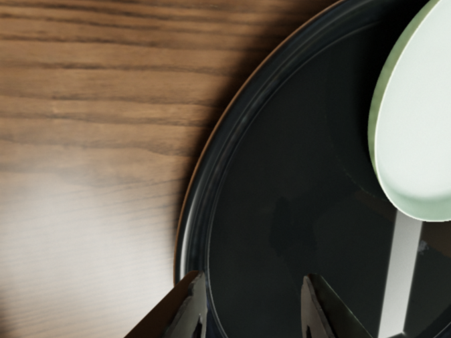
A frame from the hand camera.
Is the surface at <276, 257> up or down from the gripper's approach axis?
Down
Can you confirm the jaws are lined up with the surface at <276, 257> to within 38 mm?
No
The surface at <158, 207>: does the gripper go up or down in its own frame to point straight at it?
Down
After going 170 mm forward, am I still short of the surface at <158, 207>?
No
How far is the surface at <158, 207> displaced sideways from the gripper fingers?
Left: 58 mm
